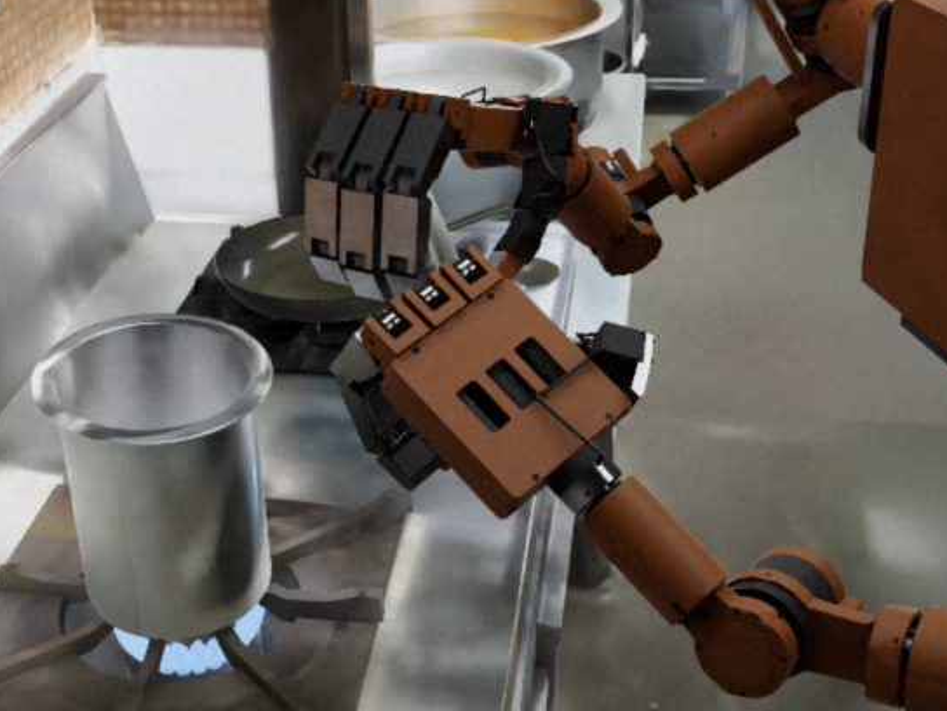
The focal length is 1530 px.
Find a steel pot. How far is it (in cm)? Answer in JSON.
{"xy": [157, 462], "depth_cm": 122.6}
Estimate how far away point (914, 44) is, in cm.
138.7
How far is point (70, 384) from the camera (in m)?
1.335
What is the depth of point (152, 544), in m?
1.260
